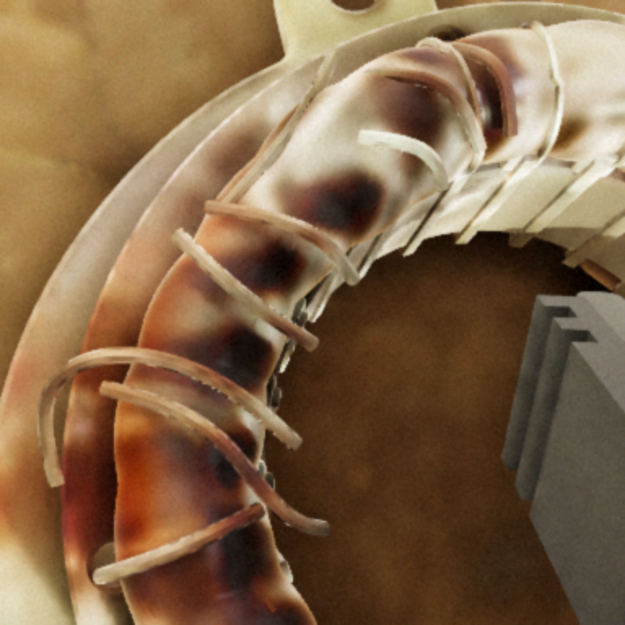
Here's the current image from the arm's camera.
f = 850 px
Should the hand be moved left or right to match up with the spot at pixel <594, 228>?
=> right
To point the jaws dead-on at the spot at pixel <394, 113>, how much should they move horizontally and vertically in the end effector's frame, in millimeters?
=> 14 right / 19 up
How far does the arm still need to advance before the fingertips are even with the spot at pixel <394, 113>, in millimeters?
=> 10
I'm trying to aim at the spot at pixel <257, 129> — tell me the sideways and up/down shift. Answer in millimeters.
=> 3 right / 15 up
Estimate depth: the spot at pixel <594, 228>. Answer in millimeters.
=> 94
